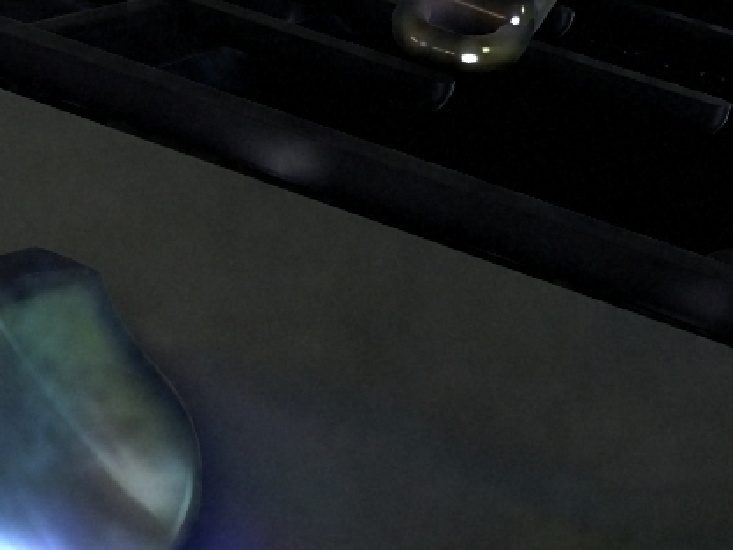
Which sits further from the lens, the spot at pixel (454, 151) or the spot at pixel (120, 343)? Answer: spot at pixel (454, 151)
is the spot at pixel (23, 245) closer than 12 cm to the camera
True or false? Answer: False
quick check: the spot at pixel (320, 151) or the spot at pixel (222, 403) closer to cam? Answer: spot at pixel (222, 403)
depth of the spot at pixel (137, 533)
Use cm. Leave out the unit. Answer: 15.0
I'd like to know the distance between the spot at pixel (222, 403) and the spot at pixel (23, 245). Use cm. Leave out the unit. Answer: 3.7
